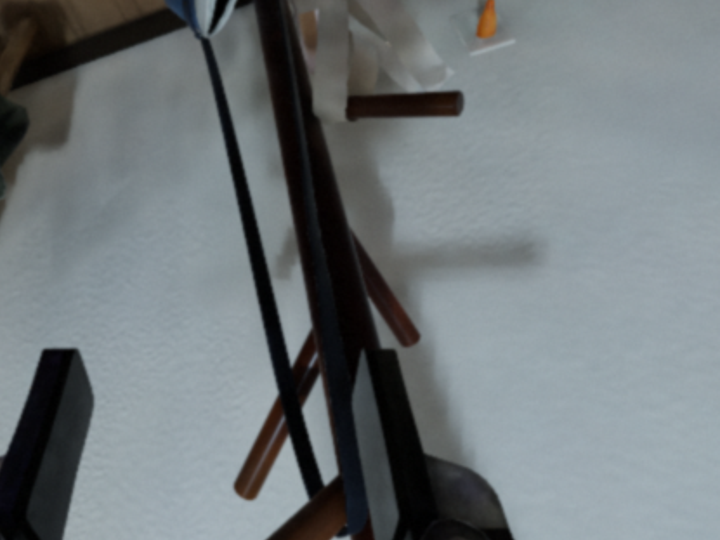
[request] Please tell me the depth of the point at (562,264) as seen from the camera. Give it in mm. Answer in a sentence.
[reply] The point at (562,264) is at a depth of 680 millimeters.
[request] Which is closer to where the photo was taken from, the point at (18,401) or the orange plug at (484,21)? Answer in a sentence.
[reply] Of the two, the point at (18,401) and the orange plug at (484,21), the one nearest the camera is the point at (18,401).
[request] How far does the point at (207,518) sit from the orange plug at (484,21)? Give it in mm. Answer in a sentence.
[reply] In the real scene, the orange plug at (484,21) and the point at (207,518) are separated by 823 millimeters, point to point.
